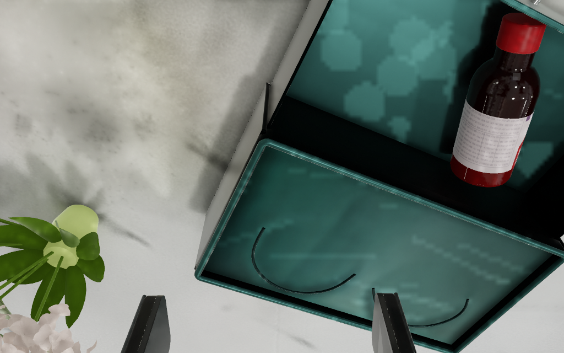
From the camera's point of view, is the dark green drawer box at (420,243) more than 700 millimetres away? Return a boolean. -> False
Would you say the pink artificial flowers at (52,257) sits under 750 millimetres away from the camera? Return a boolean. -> True
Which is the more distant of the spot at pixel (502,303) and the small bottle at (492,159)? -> The spot at pixel (502,303)
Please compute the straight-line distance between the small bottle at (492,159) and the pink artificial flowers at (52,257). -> About 348 millimetres
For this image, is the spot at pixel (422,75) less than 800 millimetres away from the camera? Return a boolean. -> True
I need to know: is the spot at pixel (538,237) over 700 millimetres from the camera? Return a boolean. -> False
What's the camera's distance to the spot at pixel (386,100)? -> About 348 millimetres
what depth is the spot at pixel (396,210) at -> About 327 millimetres
